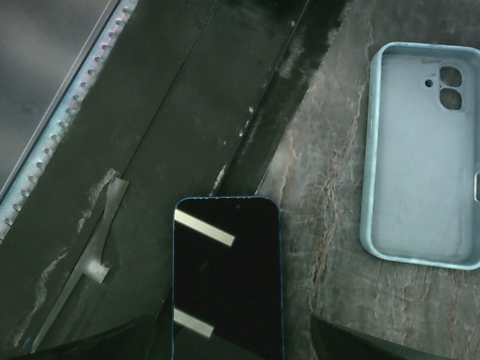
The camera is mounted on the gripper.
left/right shift for the light blue phone case near (406, 220): right by 0.12 m
jaw tips to the light blue phone case near (406, 220) forward along the approach axis: 0.04 m
the black phone near (224, 253) offset from fingertips: left by 0.01 m, up by 0.01 m and forward by 0.03 m
pixel (474, 180) lateral side vs the fingertips: right
left-right and up-down from the tool axis to pixel (64, 236): left by 0.12 m and up by 0.02 m
